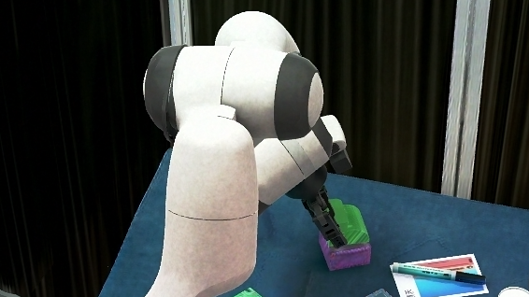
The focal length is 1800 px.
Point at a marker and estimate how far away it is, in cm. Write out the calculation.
Position in the image: (416, 272)
Edges: (392, 267), (455, 276)
Size in the image = sqrt((455 - 392)**2 + (276 - 267)**2) = 64 px
True size ~ 9.9 cm
Distance from the camera = focal length * true size / size in the image = 1800 * 9.9 / 64 = 278.4 cm
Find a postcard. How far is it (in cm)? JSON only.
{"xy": [418, 289], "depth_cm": 279.1}
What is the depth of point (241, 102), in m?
2.128
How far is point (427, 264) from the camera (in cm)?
283.2
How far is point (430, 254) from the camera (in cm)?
285.2
